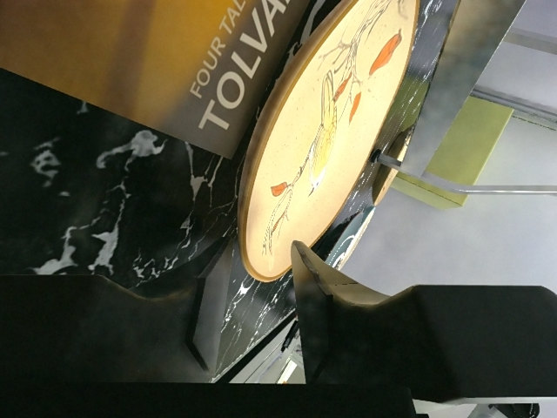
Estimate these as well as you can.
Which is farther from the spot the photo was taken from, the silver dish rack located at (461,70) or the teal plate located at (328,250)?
Looks like the teal plate.

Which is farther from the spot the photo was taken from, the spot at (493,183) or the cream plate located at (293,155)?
Looks like the spot at (493,183).

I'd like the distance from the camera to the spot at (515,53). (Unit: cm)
Approximately 66.9 centimeters.

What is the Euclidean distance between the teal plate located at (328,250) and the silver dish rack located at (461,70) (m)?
Close to 0.250 meters.

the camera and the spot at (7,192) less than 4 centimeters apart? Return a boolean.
false

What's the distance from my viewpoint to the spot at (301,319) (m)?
It's 0.122 meters away.

